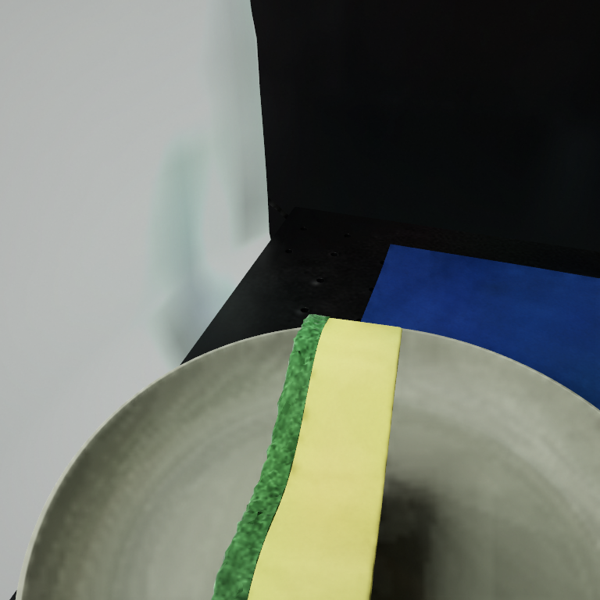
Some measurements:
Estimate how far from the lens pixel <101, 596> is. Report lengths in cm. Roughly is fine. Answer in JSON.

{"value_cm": 19}

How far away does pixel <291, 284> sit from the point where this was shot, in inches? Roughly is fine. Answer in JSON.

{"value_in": 13}

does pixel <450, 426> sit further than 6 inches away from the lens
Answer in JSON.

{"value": true}

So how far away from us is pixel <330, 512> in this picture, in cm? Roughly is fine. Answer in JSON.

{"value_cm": 14}

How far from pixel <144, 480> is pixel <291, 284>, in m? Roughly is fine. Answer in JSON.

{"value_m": 0.15}

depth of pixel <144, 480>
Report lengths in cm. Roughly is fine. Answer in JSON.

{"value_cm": 22}

